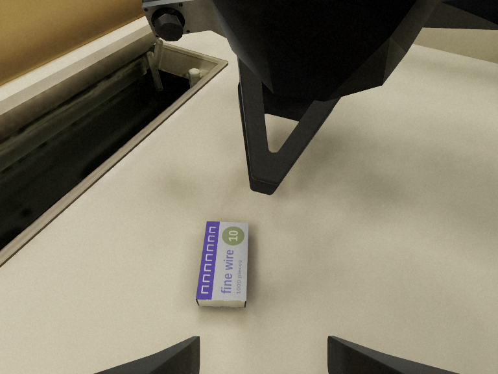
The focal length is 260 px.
<question>tell me up or down in the wrist image to point at the cable tray located at [30, 105]</question>
<answer>up</answer>
<question>I need to line up with the cable tray located at [30, 105]. How far sideways? A rough figure will do. Spell it out.</question>
<answer>eighteen centimetres left</answer>
<question>Sideways distance, fingertips to point [77, 85]? A rough figure will do. Spell it out.</question>
<answer>eighteen centimetres left</answer>
<question>How should the TCP move vertically in its camera image, up or down, to point straight at point [229, 267]?</question>
<answer>up</answer>
